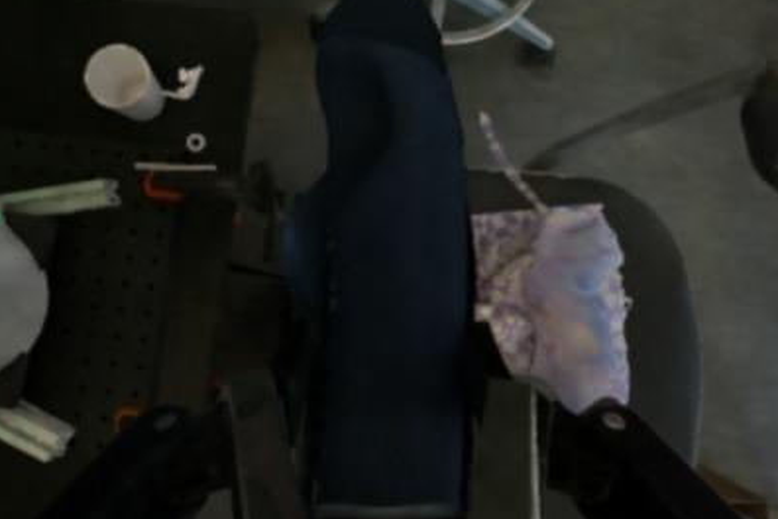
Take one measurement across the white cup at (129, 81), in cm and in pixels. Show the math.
Physical span ≈ 5.9 cm
Edge pixels: (96, 100), (151, 70)
Span in the image = √((151 − 96)² + (100 − 70)²) = 63 px
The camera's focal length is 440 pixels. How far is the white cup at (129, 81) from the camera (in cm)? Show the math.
Distance from the camera = focal length × physical span / span in the image = 440 × 5.9 / 63 = 41.2 cm
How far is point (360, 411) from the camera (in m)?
0.13
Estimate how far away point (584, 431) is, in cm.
10.7
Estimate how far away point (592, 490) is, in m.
0.11
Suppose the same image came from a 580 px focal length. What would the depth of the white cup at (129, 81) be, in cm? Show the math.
Distance from the camera = focal length × physical span / span in the image = 580 × 5.9 / 63 = 54.3 cm
